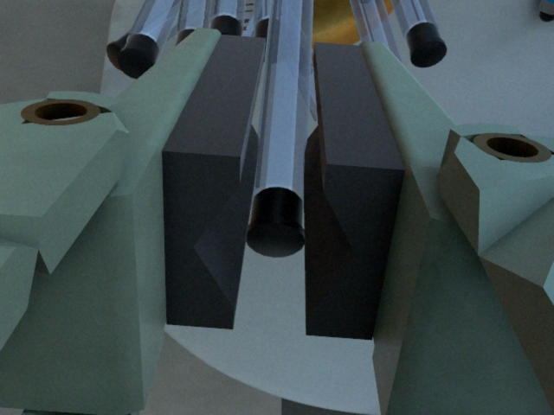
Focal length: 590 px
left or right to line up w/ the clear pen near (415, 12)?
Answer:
The clear pen near (415, 12) is positioned to the gripper's right.
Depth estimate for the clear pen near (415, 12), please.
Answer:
The z-distance from the camera to the clear pen near (415, 12) is 15.8 centimetres.
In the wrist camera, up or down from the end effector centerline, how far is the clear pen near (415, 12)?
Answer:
According to the wrist camera, the clear pen near (415, 12) sits relative to the claw's center line at 0.3 centimetres up.
